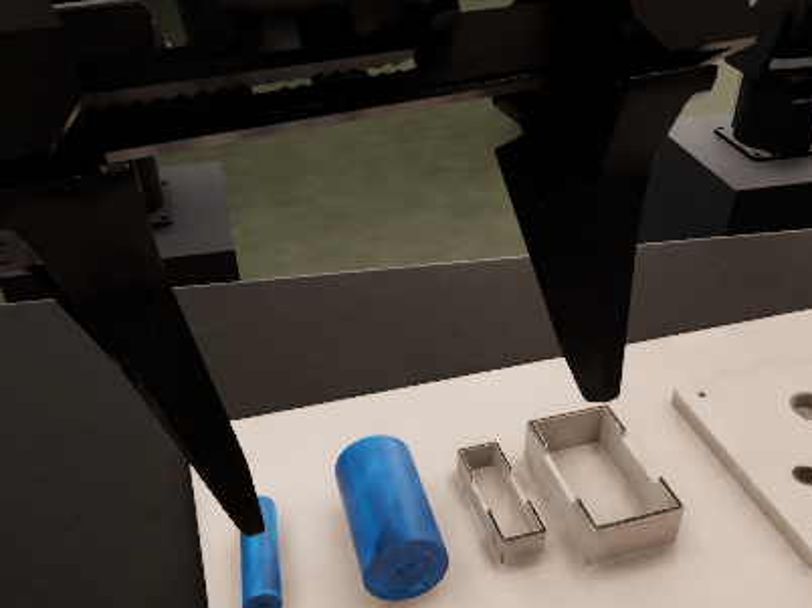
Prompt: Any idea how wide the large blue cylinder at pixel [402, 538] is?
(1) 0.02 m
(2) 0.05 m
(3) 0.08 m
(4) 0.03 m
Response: (4) 0.03 m

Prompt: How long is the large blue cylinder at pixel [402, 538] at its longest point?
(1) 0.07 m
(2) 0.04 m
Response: (1) 0.07 m

